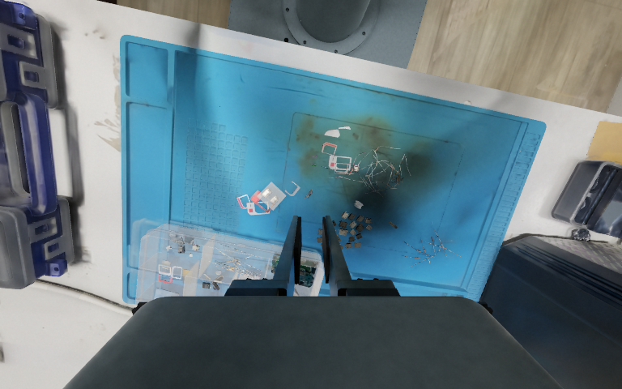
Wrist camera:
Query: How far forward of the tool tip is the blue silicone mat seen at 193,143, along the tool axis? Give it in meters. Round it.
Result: 0.07 meters
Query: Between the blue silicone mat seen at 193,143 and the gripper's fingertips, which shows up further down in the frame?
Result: The gripper's fingertips
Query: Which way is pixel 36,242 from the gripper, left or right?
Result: Left
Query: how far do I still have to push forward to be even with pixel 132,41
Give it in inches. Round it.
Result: 3 inches
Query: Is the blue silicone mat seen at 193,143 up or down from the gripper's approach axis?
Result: Up
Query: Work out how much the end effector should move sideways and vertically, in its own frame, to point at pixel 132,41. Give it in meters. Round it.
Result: Left: 0.17 meters, up: 0.16 meters
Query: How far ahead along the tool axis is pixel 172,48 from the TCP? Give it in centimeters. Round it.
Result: 7 centimeters
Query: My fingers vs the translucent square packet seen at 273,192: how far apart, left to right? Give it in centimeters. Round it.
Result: Left: 4 centimeters
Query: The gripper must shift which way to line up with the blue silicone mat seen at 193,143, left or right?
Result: Left
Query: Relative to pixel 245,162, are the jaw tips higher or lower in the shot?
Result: Lower
